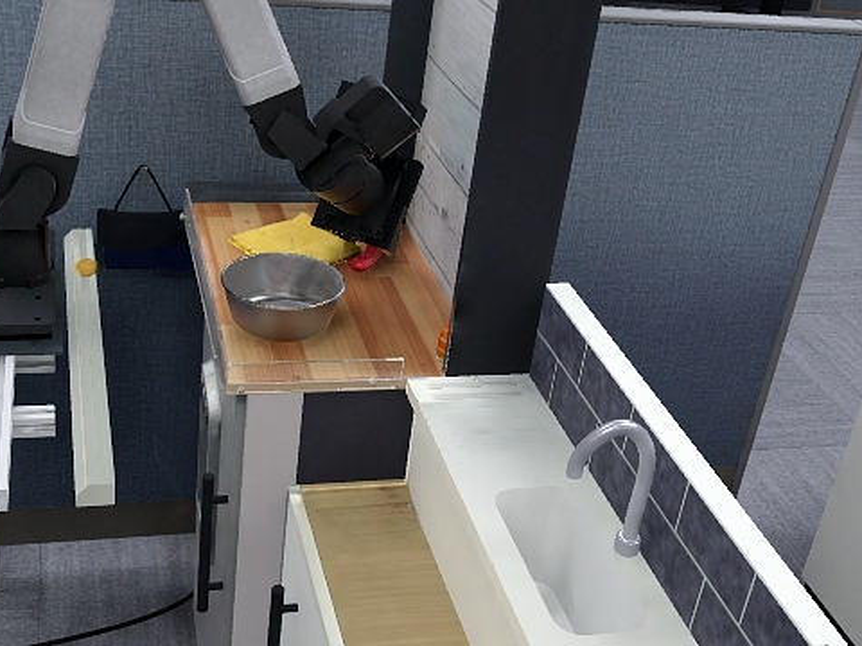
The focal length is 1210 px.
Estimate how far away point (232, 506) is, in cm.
116.5
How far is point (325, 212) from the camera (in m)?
1.265
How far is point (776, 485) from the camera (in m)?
2.111
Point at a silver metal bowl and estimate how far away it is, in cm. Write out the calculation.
Position in the image: (300, 302)
Endpoints: (226, 297), (339, 297)
Size in pixels = 339 − 226 = 113 px
Actual size ≈ 10.7 cm
Distance from the camera = focal length × actual size ÷ size in pixels = 1210 × 10.7 ÷ 113 = 114.6 cm
